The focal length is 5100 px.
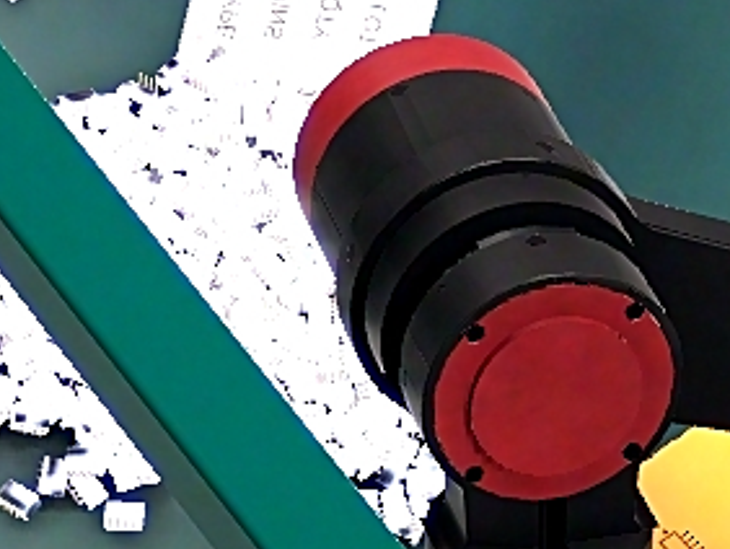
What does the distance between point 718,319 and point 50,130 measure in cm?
16.7

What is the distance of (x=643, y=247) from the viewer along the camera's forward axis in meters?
0.98

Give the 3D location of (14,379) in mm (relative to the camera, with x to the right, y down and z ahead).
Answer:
(-95, 28, 1384)

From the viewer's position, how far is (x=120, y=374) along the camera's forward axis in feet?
2.83

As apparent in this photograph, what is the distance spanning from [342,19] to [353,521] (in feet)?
2.03

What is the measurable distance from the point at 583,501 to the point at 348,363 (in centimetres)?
42.0

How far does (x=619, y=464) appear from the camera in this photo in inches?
37.76

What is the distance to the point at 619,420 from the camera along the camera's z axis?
95.2 centimetres

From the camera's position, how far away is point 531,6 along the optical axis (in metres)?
1.45

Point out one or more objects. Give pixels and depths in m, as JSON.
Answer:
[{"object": "tiny connector", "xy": [27, 415], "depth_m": 1.373}]

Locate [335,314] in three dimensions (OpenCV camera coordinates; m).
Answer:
(-0.008, 0.011, 1.388)

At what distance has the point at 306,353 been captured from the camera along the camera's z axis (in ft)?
4.52

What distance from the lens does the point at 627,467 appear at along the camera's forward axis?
37.81 inches

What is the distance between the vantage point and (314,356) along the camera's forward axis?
4.520 feet

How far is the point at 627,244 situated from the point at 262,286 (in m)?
0.43
